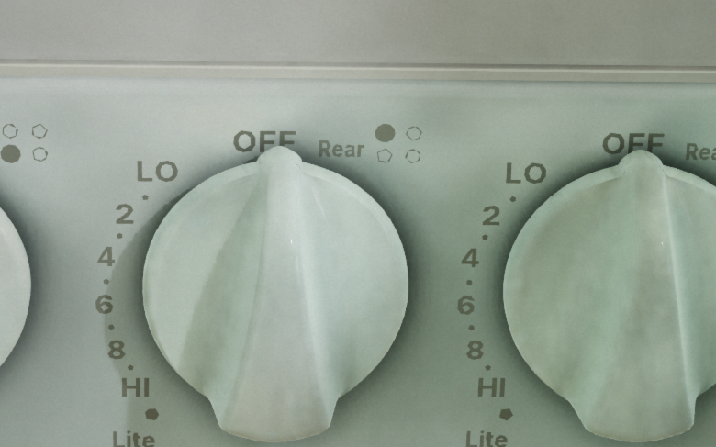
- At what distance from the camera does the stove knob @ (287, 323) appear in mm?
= 495
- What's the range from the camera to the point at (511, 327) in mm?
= 519
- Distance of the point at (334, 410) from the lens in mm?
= 536
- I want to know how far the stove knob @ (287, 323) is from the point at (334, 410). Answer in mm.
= 46
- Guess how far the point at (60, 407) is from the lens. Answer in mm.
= 533
